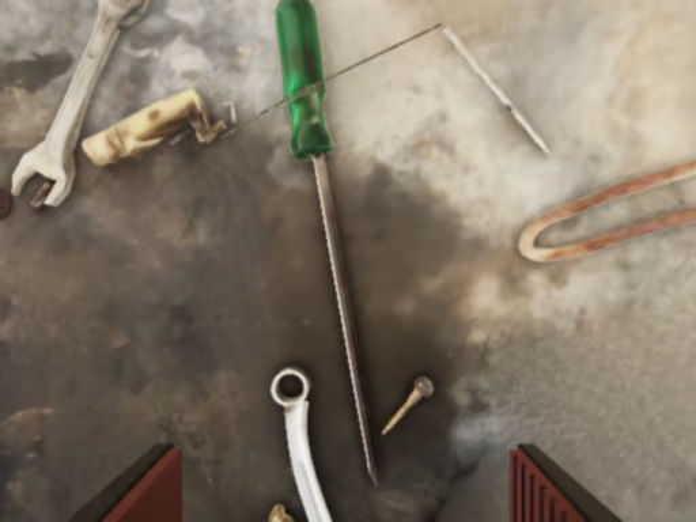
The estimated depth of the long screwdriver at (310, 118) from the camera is 23.2 cm.
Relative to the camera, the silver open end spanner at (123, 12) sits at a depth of 25.3 cm.
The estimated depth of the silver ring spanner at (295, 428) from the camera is 23.5 cm.
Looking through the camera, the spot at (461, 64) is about 25.8 cm away.
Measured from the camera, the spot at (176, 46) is 25.8 cm away.
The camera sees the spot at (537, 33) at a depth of 26.0 cm.
